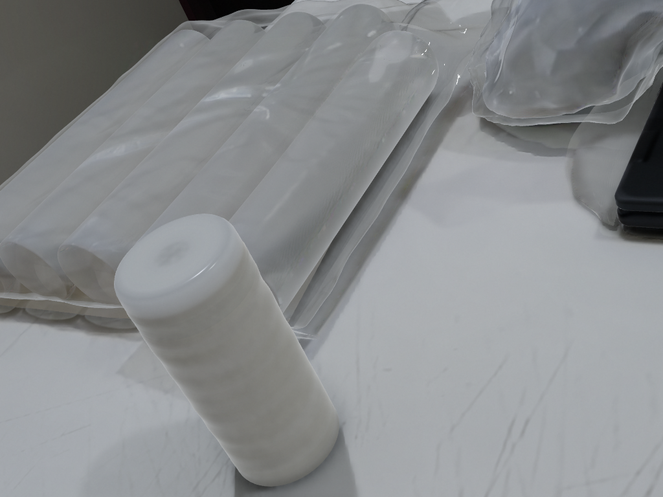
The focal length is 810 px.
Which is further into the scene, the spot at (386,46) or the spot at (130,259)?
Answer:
spot at (386,46)
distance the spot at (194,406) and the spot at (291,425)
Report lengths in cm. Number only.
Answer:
4.2
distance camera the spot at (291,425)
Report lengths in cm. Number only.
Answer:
34.4
